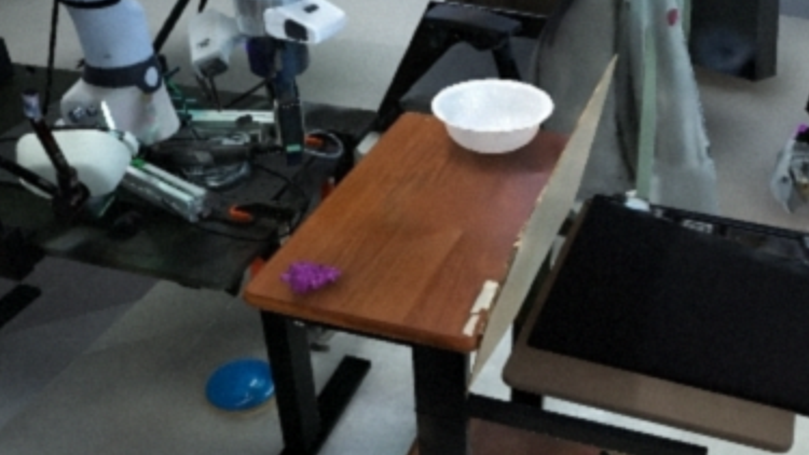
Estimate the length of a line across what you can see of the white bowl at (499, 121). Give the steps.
True size ≈ 19.3 cm
Opposite edges: (435, 116), (550, 116)
Size in the image = 550 − 435 = 115 px
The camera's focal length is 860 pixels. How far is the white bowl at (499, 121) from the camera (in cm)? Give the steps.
Depth = focal length × true size ÷ size in the image = 860 × 19.3 ÷ 115 = 144.3 cm
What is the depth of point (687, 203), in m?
2.252
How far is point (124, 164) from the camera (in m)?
1.329
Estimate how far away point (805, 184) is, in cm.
256.9
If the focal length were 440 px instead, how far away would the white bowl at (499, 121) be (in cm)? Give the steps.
Depth = focal length × true size ÷ size in the image = 440 × 19.3 ÷ 115 = 73.8 cm
